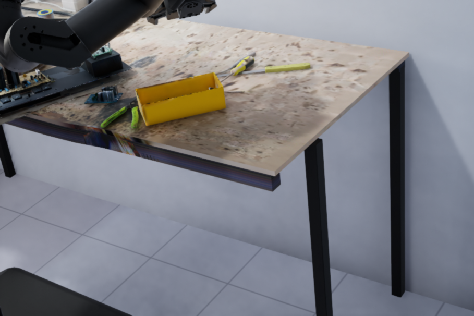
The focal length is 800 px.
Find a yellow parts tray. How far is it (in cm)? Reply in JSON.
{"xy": [192, 106], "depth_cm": 175.1}
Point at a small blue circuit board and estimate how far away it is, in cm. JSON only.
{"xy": [107, 94], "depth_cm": 187.0}
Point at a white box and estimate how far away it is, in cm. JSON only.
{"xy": [67, 0], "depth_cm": 245.4}
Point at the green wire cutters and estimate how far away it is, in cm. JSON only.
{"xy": [132, 106], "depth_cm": 181.8}
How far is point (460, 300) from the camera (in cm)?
223.3
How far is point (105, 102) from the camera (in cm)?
187.3
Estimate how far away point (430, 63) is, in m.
1.938
